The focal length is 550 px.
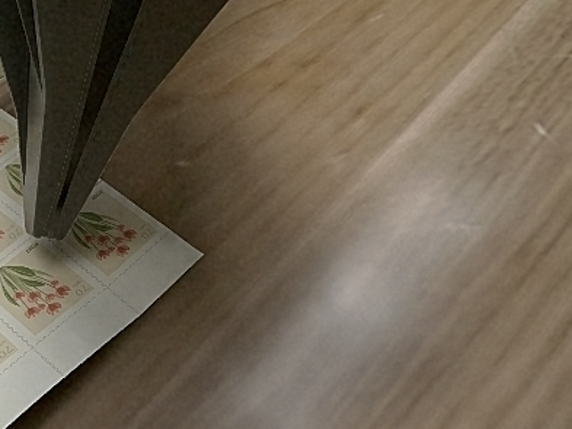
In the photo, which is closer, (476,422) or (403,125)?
(476,422)

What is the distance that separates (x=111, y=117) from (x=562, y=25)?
0.495ft

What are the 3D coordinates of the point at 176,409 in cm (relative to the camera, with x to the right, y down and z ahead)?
(-2.4, 4.2, 11.3)

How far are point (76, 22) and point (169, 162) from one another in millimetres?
65

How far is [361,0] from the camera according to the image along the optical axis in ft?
0.64

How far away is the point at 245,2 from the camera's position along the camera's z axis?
7.55 inches

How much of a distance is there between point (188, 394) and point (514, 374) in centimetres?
7.1

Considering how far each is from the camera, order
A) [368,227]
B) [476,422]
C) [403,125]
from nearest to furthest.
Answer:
[476,422], [368,227], [403,125]

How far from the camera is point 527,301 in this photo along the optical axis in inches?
5.38

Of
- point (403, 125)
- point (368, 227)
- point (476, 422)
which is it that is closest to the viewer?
point (476, 422)

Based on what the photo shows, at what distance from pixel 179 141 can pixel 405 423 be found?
93 mm

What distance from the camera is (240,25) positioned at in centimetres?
18.5

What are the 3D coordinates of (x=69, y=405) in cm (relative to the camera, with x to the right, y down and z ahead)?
(-4.7, 4.2, 11.1)

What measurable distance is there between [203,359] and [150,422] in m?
0.02

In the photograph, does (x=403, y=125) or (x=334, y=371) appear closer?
(x=334, y=371)

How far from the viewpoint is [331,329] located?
5.03 inches

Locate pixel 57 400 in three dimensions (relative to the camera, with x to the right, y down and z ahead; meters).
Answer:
(-0.050, 0.041, 0.111)

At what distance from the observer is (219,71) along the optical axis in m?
0.17

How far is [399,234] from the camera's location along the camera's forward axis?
0.14 m

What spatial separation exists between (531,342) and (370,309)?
0.04 meters

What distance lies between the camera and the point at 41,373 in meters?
0.11

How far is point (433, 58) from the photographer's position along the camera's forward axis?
7.13 inches
